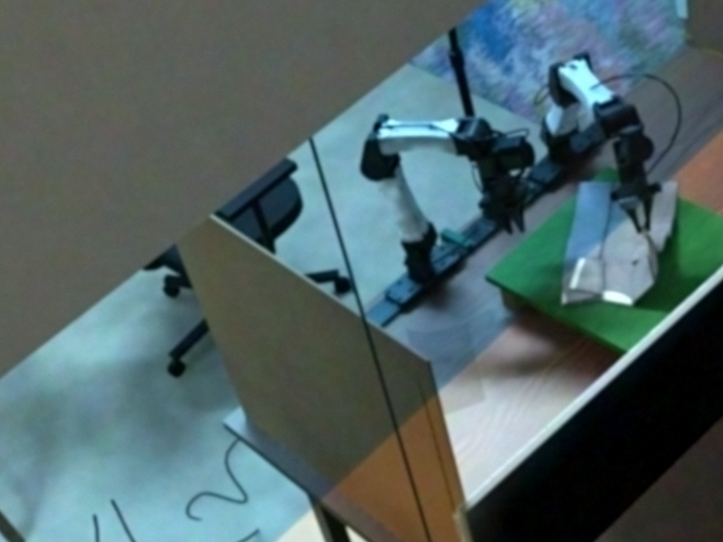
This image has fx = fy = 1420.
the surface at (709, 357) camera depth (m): 2.83
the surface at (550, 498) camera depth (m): 2.64
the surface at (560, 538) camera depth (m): 2.73
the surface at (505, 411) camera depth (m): 3.10
